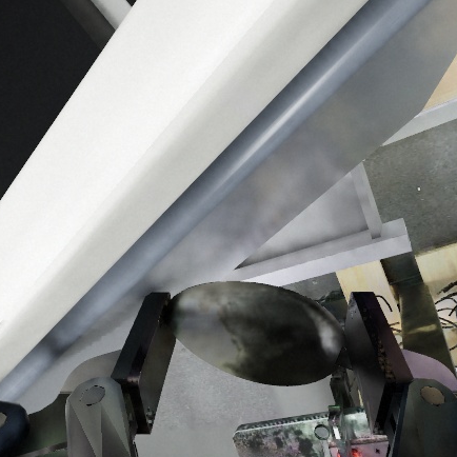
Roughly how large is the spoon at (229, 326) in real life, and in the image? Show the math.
Physical size: about 6.3 cm
Edge pixels: (165, 314), (346, 350)
Apparent size = sqrt((346 - 165)^2 + (350 - 314)^2) = 185 px
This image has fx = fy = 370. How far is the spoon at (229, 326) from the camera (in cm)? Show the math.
Depth = focal length * physical size / apparent size = 370 * 6.3 / 185 = 12.6 cm
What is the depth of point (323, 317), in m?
0.128
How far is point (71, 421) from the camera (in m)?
0.078
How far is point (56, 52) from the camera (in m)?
0.264
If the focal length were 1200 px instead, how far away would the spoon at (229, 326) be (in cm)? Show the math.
Depth = focal length * physical size / apparent size = 1200 * 6.3 / 185 = 40.9 cm
